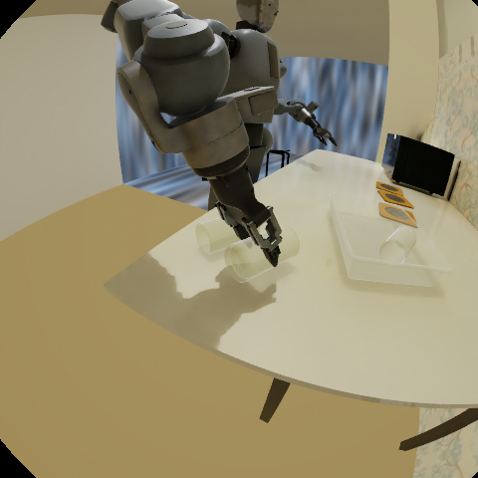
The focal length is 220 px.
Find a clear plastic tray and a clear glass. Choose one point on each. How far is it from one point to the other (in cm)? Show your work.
Clear plastic tray: at (357, 244), depth: about 48.5 cm
Clear glass: at (253, 263), depth: about 32.3 cm
Offset across the image: about 24.4 cm
Depth offset = 48.5 - 32.3 = 16.2 cm
Distance = sqrt(offset across the image^2 + depth offset^2) = sqrt(24.4^2 + 16.2^2) = 29.3 cm
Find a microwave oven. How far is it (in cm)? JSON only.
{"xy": [397, 161], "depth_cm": 101.6}
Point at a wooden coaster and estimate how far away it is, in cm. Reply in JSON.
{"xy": [386, 198], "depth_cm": 79.8}
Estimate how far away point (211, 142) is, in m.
0.192
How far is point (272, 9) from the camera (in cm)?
50.3
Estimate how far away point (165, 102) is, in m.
0.156
